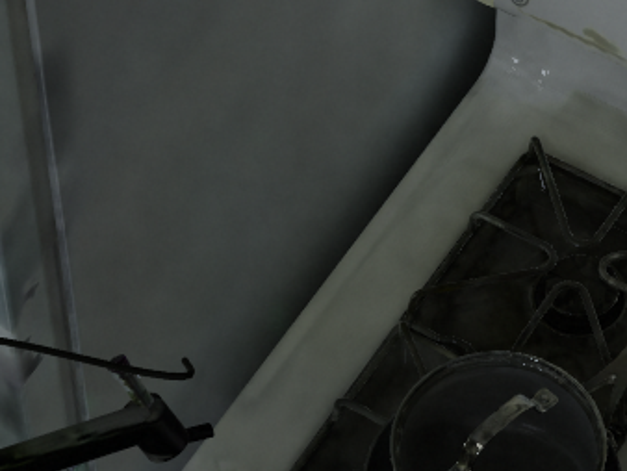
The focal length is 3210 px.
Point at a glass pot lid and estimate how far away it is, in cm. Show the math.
Pixel: (468, 414)
Endpoints: (389, 446), (606, 446)
Size in pixels = 606 − 389 = 217 px
Real size ≈ 16.9 cm
Depth = focal length × real size / size in pixels = 3210 × 16.9 / 217 = 250.0 cm
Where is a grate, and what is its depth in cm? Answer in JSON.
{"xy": [473, 282], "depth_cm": 270.6}
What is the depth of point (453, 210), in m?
2.798
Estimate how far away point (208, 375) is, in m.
2.675
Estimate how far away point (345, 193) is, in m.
2.784
